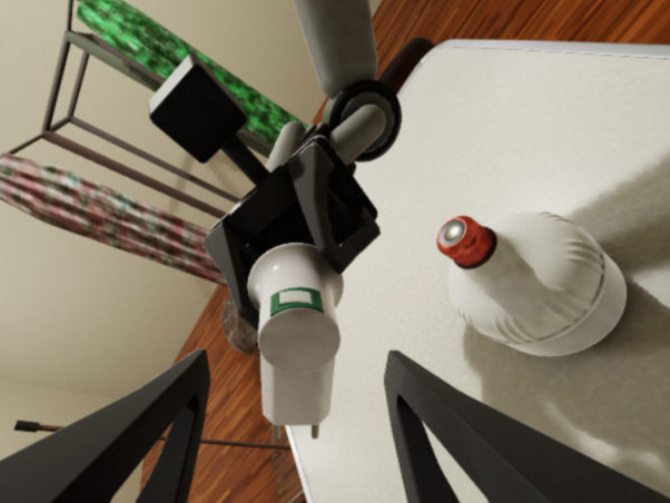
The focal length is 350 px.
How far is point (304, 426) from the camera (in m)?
0.54
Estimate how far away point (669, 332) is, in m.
0.24
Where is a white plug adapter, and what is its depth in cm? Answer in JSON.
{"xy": [295, 316], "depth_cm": 12.8}
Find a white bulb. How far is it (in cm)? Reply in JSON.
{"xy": [581, 294], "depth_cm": 21.7}
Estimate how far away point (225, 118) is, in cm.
20.6
